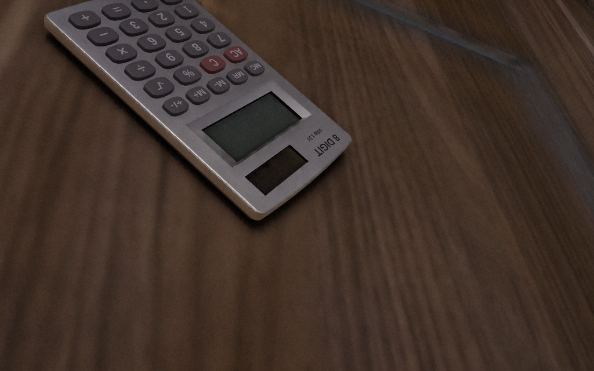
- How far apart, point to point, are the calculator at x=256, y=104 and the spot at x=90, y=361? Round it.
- 9 cm.
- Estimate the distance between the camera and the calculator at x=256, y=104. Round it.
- 18 cm.
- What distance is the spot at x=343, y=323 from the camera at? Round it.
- 14 cm.
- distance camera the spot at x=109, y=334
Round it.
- 11 cm.
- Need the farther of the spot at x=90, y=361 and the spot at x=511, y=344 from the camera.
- The spot at x=511, y=344.
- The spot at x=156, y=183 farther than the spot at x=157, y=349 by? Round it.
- 3 cm.
